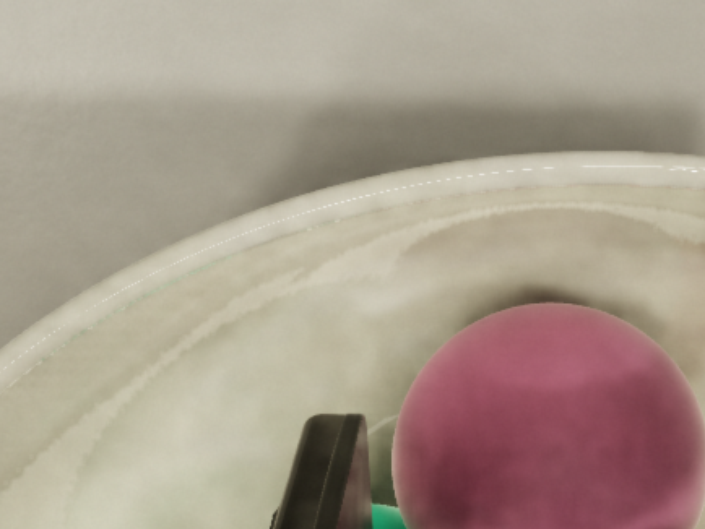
Relative to where the gripper currently aims, the spot at pixel (x=364, y=271) lies 2.7cm left and 2.1cm up.
Relative to where the gripper currently aims, the spot at pixel (x=177, y=417) lies 5.2cm left and 0.1cm up.
Counting only the direction the gripper points, the spot at pixel (x=177, y=417) is ahead of the jaw tips by 1.6cm.
